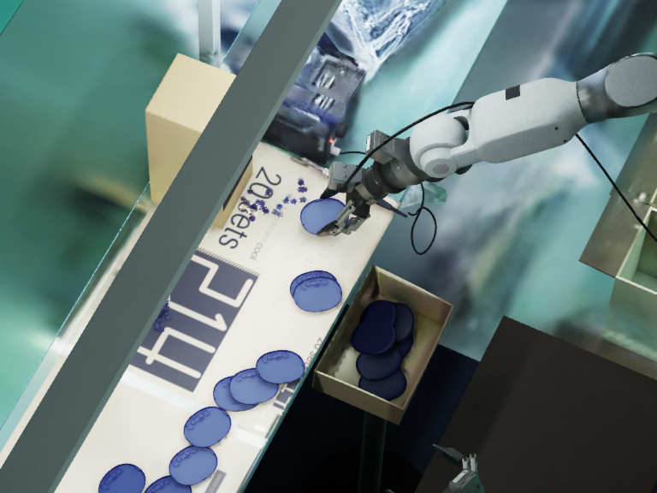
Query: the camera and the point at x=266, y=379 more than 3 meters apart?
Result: yes
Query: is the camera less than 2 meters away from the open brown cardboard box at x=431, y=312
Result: no
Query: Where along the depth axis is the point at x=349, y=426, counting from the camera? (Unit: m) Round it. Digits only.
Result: 5.2
